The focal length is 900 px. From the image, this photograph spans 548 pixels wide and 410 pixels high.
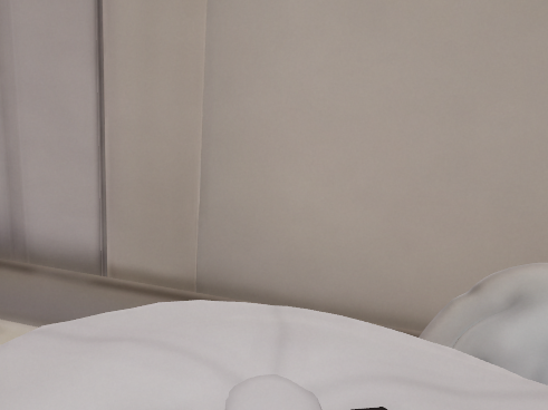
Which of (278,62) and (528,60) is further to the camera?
(278,62)

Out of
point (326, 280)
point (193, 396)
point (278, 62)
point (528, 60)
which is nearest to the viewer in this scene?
point (193, 396)

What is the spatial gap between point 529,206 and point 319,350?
1.482 feet

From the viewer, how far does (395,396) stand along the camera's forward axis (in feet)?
0.349

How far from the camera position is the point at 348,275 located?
585 millimetres

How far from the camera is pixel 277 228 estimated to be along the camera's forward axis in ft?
1.910

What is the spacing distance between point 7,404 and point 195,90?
461 mm

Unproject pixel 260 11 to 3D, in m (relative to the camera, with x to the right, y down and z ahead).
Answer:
(-0.008, -0.112, 0.525)

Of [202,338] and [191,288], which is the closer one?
[202,338]

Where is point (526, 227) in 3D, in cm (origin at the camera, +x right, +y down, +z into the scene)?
(15.1, 1.4, 54.4)

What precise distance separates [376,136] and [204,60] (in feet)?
0.371

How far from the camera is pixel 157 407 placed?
0.097 m

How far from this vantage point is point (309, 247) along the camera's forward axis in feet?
1.912

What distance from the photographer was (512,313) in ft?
1.223

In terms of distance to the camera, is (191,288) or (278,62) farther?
(191,288)

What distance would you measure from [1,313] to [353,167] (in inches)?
9.27

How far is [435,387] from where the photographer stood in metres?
0.114

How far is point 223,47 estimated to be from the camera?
539 millimetres

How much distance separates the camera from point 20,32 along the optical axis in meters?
0.565

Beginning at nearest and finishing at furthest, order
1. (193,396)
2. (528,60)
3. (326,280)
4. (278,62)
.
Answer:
(193,396), (528,60), (278,62), (326,280)

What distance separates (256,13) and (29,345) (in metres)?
0.430

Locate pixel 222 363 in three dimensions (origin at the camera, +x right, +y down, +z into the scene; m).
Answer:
(-0.006, 0.019, 0.104)

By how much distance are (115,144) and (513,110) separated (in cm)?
24.7
